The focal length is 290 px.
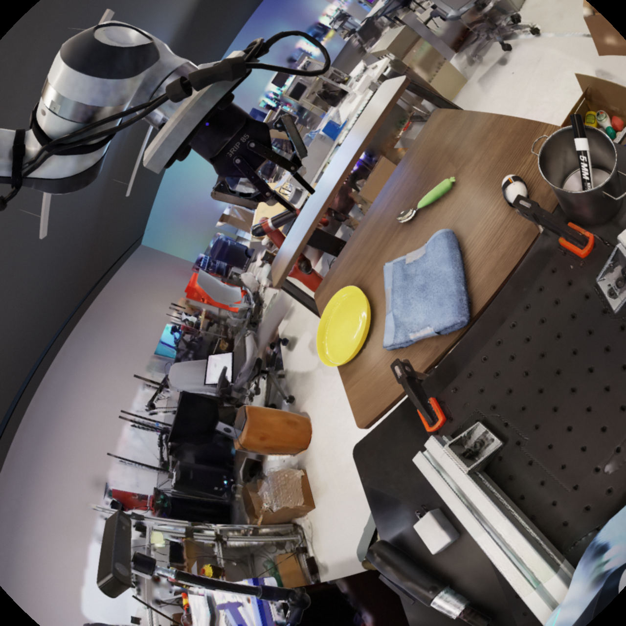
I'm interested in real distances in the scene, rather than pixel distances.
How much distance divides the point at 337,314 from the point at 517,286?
43.9 centimetres

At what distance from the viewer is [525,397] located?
0.22m

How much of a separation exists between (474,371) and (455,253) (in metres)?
0.19

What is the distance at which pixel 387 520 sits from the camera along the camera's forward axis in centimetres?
32.1

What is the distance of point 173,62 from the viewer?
0.19 meters

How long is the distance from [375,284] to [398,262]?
95 mm

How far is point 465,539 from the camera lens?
218mm

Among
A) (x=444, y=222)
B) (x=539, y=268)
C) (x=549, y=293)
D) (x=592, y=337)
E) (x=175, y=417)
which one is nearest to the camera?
(x=592, y=337)

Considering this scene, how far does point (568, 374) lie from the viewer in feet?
0.62

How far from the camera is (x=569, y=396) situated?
182 mm

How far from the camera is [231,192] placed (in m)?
0.33

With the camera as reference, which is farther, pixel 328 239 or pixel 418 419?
pixel 328 239

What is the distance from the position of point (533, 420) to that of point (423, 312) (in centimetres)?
24.0

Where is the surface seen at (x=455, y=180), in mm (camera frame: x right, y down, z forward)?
(257, -240, 436)

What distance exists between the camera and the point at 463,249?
404mm

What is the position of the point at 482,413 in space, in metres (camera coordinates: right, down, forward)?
(0.185, 0.110, 0.261)

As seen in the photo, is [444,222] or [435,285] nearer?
[435,285]
